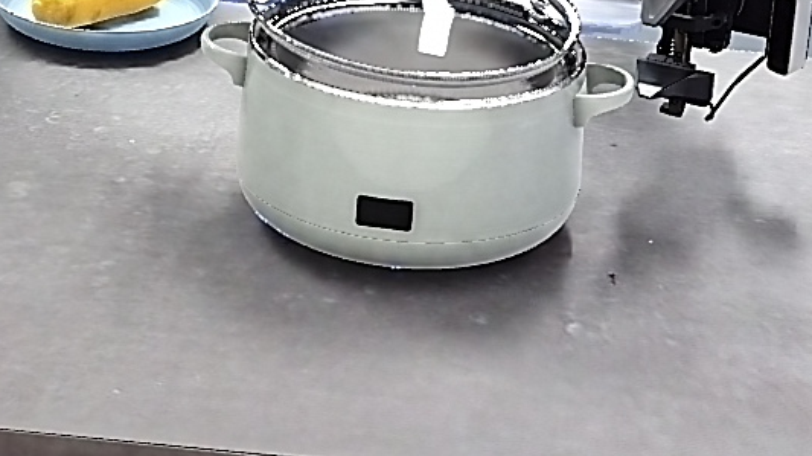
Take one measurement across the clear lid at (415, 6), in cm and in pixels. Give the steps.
Physical size ≈ 23.5 cm
Opposite edges: (248, 6), (573, 6)
Apparent size = 573 − 248 = 325 px
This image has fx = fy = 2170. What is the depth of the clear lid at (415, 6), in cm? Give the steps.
Distance = focal length × physical size / apparent size = 2170 × 23.5 / 325 = 156.9 cm
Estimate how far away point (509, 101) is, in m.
1.446
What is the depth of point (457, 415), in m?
1.331
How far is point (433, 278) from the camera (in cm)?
149.9
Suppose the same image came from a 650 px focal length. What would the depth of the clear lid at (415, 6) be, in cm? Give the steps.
Distance = focal length × physical size / apparent size = 650 × 23.5 / 325 = 47.0 cm
